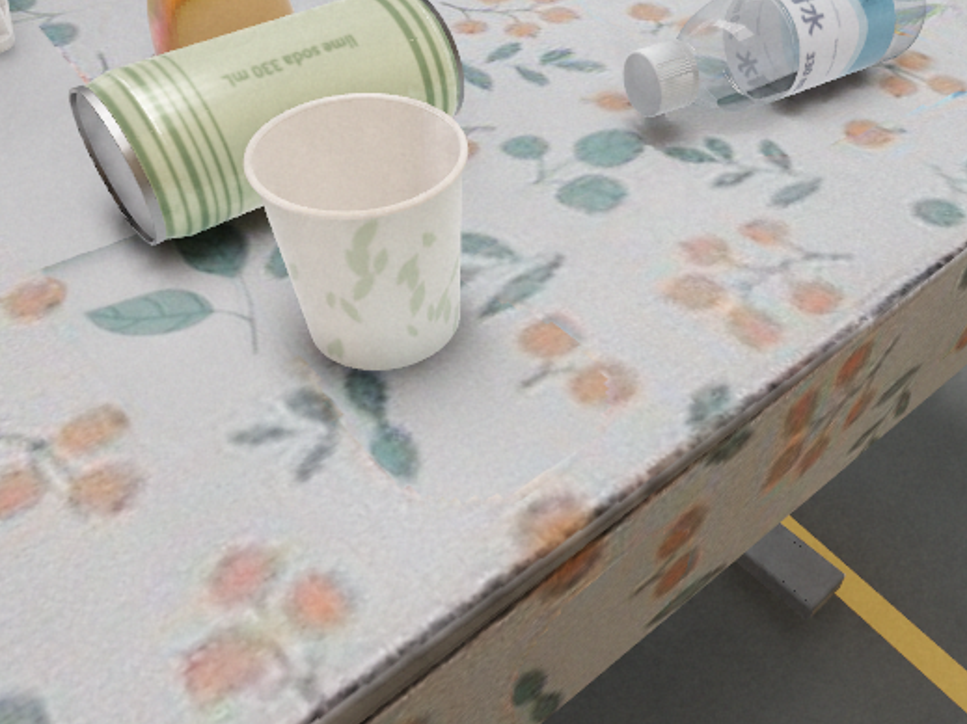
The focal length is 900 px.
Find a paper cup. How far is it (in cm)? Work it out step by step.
Position in the image: (403, 162)
Edges: (355, 93), (355, 368)
Apparent span = 368 − 93 = 275 px
True span ≈ 9.5 cm
Distance = focal length × true span / apparent span = 900 × 9.5 / 275 = 31.1 cm
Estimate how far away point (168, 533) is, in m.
0.27
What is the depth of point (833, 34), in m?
0.43
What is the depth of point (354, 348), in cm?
31.1
